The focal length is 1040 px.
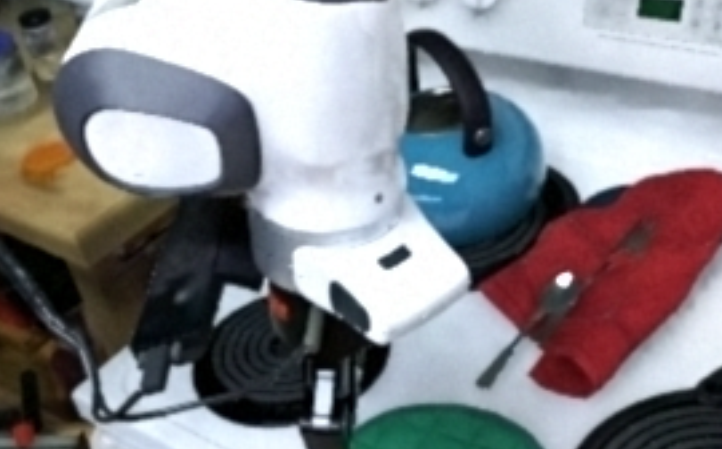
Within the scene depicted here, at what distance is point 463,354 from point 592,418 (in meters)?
0.139

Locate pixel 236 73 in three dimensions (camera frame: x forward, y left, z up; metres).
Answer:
(0.500, 0.059, 0.070)

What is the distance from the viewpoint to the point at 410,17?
1.208m

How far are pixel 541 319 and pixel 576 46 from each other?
0.301 metres

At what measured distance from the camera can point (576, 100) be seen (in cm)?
119.1

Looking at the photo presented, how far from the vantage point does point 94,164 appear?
1.736ft

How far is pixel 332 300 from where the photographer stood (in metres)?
0.555

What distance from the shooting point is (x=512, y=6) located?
112.5 cm

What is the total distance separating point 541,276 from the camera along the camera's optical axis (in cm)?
99.0

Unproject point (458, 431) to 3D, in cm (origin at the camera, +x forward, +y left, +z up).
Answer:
(85.7, -8.1, -17.3)

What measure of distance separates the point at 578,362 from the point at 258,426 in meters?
0.284

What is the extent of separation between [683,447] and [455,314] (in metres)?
0.263

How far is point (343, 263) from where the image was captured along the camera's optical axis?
54.8 cm

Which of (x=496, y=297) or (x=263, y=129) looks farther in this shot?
(x=496, y=297)

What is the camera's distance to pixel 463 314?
3.248ft
